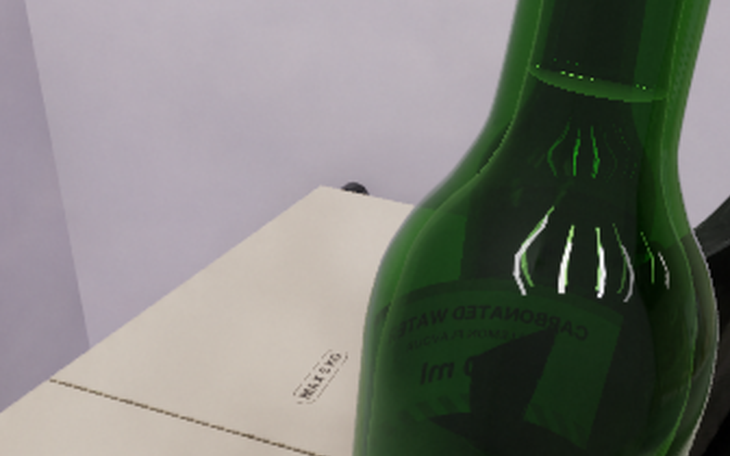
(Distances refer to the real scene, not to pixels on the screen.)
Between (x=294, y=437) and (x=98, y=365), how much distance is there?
0.089 metres

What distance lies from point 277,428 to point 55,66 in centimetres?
37.2

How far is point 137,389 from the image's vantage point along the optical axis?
259 mm

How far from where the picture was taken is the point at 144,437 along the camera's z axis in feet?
0.773

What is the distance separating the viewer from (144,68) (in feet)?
1.631

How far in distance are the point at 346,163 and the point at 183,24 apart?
150mm

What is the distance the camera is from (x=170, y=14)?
479mm

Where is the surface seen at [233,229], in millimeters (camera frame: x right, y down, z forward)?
(-104, 2, 550)

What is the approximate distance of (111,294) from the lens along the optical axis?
0.584 m

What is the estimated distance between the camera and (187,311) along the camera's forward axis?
308 millimetres

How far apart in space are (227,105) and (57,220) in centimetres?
16.4

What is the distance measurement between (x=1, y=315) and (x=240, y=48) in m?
0.247

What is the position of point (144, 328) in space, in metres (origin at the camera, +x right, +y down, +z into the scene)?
(-0.093, 0.045, 0.295)

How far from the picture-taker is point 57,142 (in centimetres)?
52.6

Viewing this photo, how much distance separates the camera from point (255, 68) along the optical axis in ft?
1.611

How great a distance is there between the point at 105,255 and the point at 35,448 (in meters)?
0.354

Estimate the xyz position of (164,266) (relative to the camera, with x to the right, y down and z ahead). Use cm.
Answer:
(-16.3, 3.3, 56.9)

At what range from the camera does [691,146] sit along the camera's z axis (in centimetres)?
49.1
